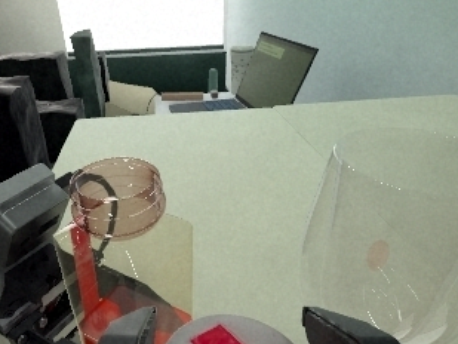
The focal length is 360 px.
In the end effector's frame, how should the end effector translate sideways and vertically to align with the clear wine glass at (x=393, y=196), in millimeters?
Right 50 mm, up 28 mm.
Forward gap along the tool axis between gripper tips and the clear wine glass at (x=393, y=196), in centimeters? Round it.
Approximately 2 cm.
